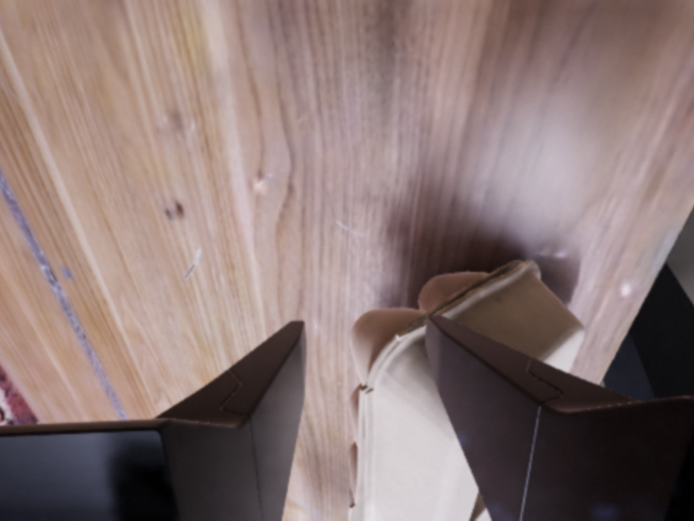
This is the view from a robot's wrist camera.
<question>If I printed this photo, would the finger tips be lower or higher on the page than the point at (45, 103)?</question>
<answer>lower</answer>
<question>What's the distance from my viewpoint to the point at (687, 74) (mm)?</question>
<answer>129</answer>
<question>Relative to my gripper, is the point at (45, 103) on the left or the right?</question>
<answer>left</answer>
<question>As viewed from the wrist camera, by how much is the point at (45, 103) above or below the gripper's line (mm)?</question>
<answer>up by 79</answer>
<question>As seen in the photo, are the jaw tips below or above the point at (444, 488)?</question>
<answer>above</answer>
